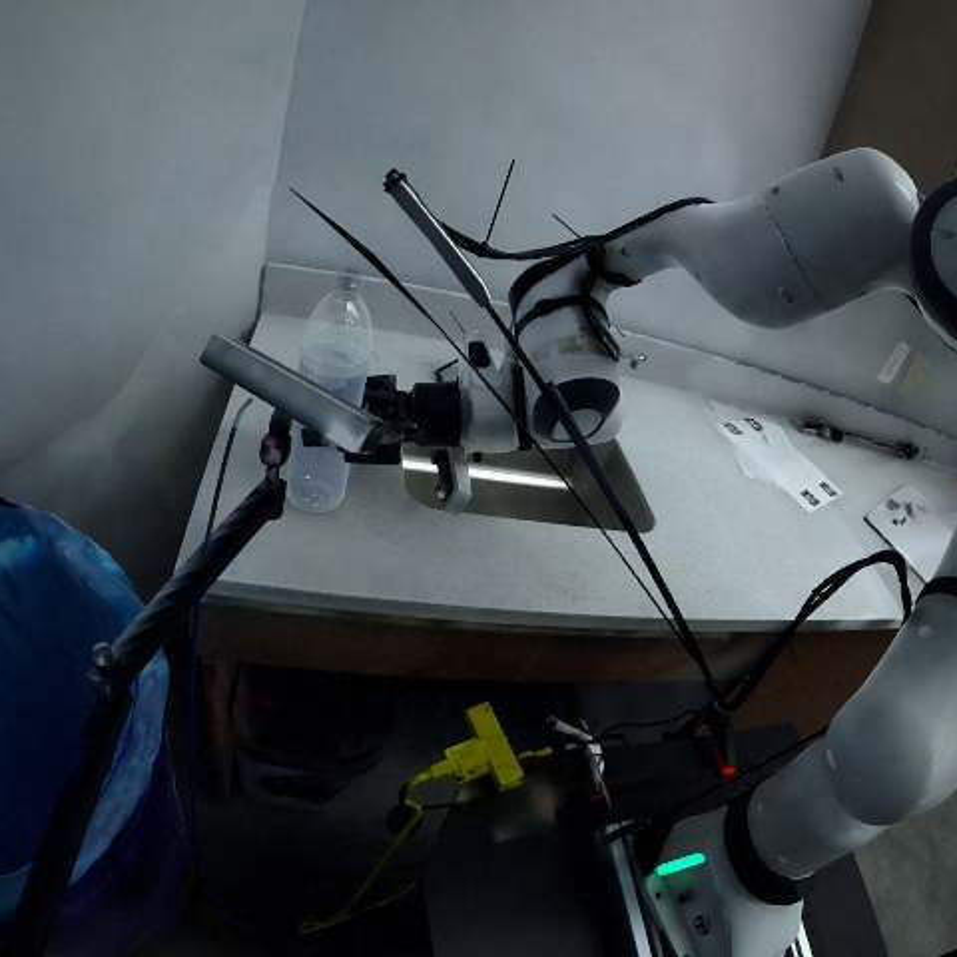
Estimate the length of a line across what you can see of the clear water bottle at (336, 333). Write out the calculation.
Actual span ≈ 6.6 cm
Edge pixels: (305, 328), (372, 339)
Span in pixels = √((372 − 305)² + (339 − 328)²) = 68 px
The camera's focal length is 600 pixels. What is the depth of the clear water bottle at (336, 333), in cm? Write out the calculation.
Depth = focal length × actual span ÷ span in pixels = 600 × 6.6 ÷ 68 = 58.2 cm
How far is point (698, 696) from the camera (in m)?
0.986
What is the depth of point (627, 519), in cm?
39.6
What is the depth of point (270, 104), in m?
0.810
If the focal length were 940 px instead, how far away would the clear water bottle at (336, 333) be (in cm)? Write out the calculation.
Depth = focal length × actual span ÷ span in pixels = 940 × 6.6 ÷ 68 = 91.2 cm
